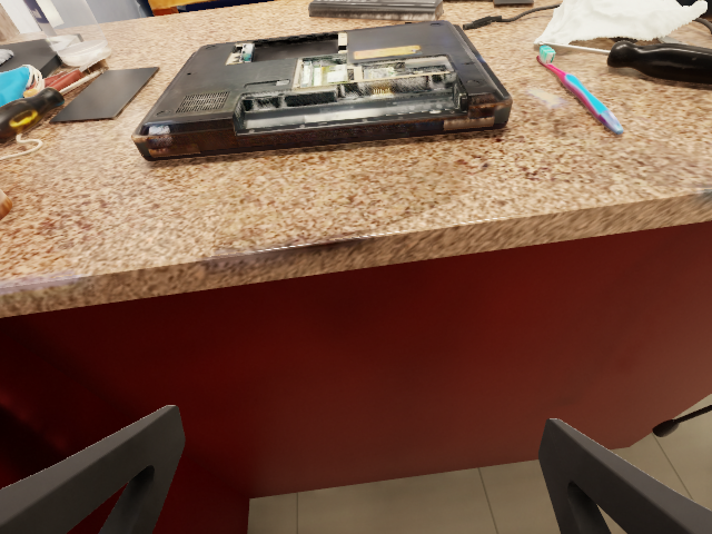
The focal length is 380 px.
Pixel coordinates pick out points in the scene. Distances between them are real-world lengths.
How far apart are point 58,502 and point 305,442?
677 mm

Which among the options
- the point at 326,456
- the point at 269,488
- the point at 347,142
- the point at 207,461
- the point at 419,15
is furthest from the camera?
the point at 269,488

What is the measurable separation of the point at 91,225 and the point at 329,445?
0.574 metres

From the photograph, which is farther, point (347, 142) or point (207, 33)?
point (207, 33)

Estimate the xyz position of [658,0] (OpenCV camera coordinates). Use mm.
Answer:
(340, -300, 423)

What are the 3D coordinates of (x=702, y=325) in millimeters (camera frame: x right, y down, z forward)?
(460, 78, 499)

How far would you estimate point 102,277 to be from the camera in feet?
0.878

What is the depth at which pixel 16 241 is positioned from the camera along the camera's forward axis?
0.297 m

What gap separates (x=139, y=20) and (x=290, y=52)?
1.462 feet

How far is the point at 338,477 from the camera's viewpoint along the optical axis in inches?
35.19

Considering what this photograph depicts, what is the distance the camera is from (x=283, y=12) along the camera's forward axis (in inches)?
25.80

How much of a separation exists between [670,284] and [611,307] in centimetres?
6.2

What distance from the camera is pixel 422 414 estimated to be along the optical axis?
63.7 centimetres

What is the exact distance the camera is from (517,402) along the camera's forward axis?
641 millimetres

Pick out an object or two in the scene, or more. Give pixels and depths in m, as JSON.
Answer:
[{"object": "black rectangular panel", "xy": [101, 99], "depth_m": 0.460}, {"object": "black laptop", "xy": [447, 67], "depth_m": 0.372}, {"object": "pink blue toothbrush", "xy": [595, 107], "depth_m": 0.344}, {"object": "black handled screwdriver", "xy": [694, 59], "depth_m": 0.358}, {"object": "red handled pliers", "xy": [96, 65], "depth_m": 0.519}]

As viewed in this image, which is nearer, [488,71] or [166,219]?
[166,219]

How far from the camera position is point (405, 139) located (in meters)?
0.350

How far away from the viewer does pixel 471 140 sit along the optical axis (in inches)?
13.37
